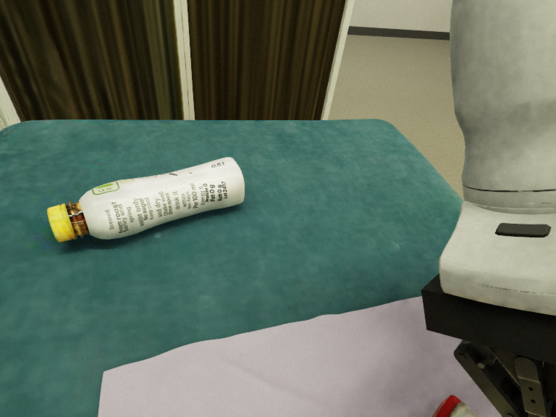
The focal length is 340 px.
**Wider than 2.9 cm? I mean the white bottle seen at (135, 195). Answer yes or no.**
Yes

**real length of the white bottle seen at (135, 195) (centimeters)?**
19.8 cm or so.

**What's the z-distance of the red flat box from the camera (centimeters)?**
Maybe 26.2 cm.

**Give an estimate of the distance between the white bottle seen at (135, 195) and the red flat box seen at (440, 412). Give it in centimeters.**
roughly 35.9 cm

